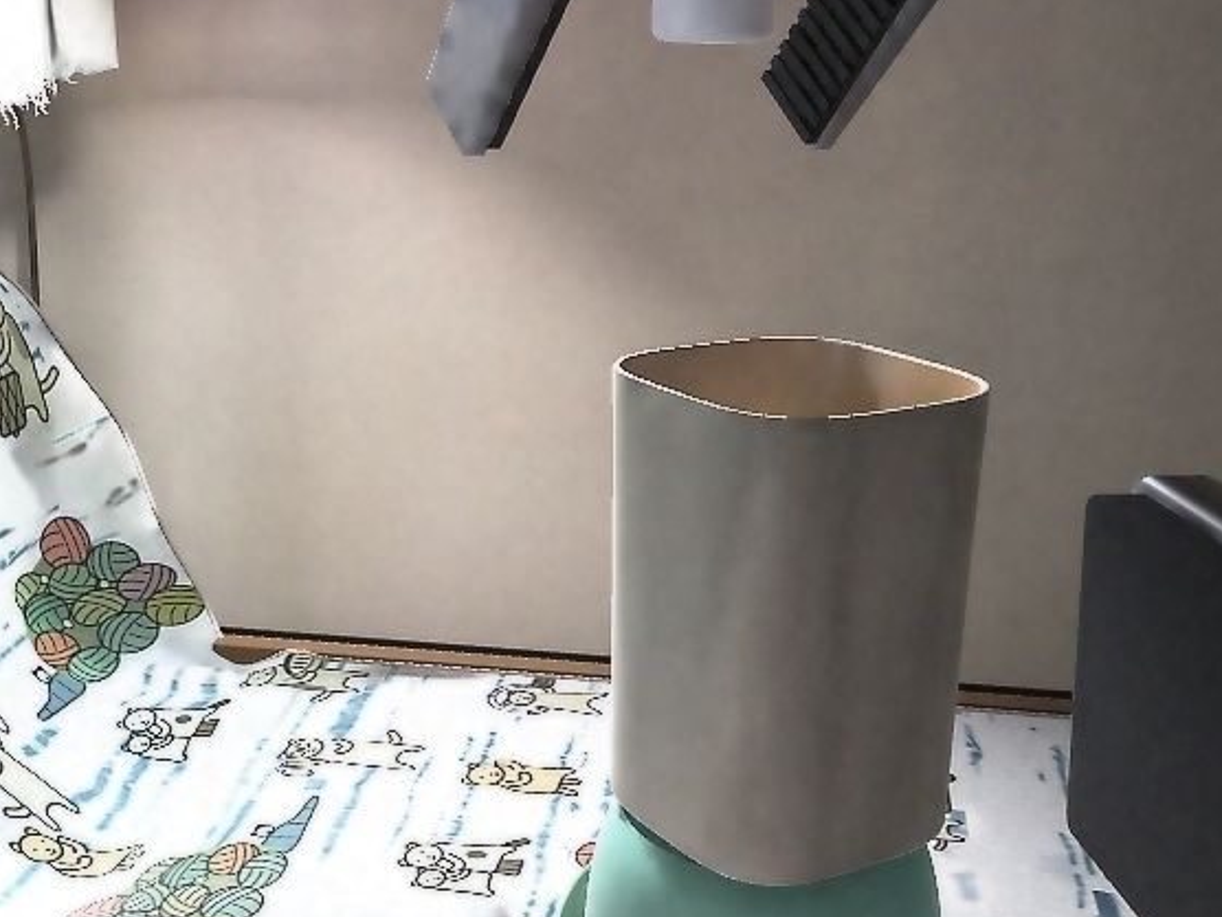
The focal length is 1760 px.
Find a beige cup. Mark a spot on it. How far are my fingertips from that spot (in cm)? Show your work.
Where the fingertips would meet: at (436, 604), depth ≈ 11.1 cm
Beige cup: at (779, 575), depth ≈ 35.5 cm
Forward = object depth − fingertip depth = 35.5 − 11.1 = 24.4 cm
Right of the fingertips ≈ 6.7 cm
Down from the fingertips ≈ 2.5 cm
Distance = √(forward² + right² + down²) = √(24.4² + 6.7² + 2.5²) = 25.4 cm
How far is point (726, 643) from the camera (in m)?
0.364
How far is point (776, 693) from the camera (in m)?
0.362
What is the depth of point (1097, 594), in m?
0.096
